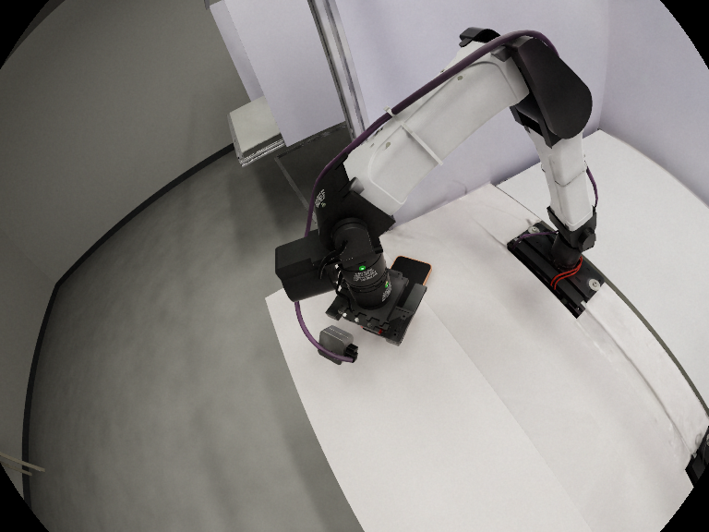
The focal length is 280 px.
### the depth at pixel column 231, row 415?
118.1 centimeters

### Estimate depth: pixel column 604, row 285.
39.7 centimeters

### i need the depth for pixel column 237, row 478
96.3 centimeters

### Along the viewing direction, how far away is pixel column 606, row 413?
26.7 centimeters

